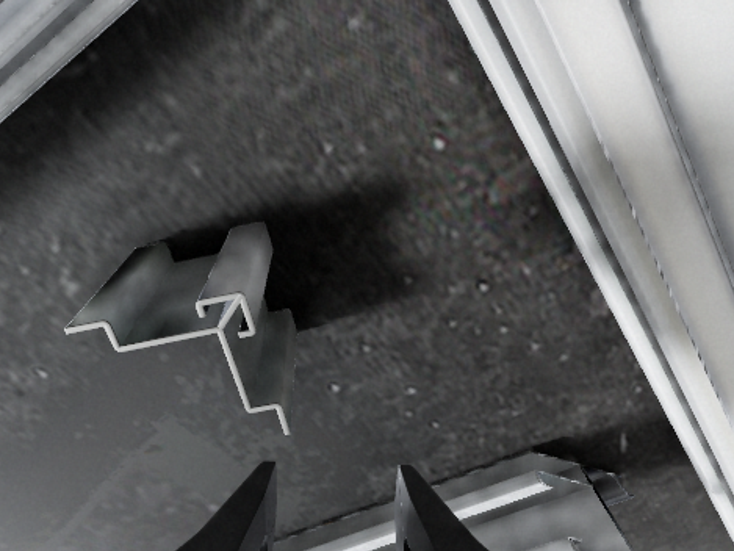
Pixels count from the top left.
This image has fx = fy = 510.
Query: Determine the axial distance between the fingertips and the grey corner connector seen at (204, 298).
Result: ~3.2 cm.
Query: How far ahead of your fingertips is point (147, 100), counting only the way the gripper faces?
Result: ~8.4 cm.
Query: The grey corner connector seen at (204, 298) — how much sideways and how much up or down to line up?
Result: Left 3.5 cm; up 3.1 cm.
Query: Work out how far left or right point (89, 165) is from the claw.
Result: Left 8.4 cm.
Query: How far in front of the tool tip does point (89, 165) sit along the tool axis, ignoring sideways offset?
Result: ~8.5 cm.
